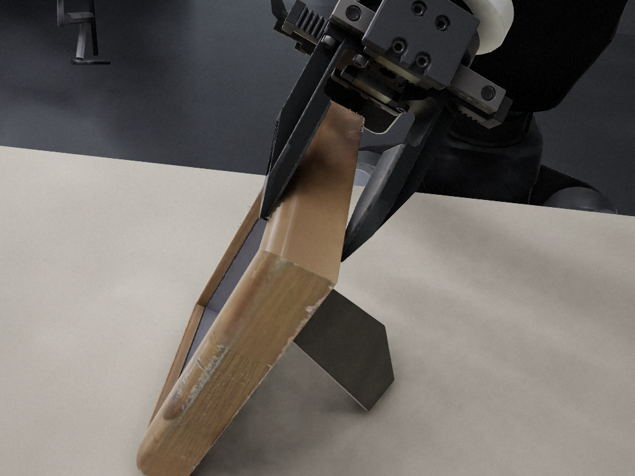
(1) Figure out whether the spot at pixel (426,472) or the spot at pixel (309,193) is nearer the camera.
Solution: The spot at pixel (309,193) is nearer the lens.
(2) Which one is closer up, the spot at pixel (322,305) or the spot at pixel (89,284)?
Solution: Pretty sure it's the spot at pixel (322,305).
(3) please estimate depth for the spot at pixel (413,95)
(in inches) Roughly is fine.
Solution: The spot at pixel (413,95) sits about 11 inches away.
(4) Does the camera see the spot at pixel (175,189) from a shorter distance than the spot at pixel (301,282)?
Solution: nope
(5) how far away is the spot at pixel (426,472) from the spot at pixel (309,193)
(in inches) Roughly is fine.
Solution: Close to 7 inches.
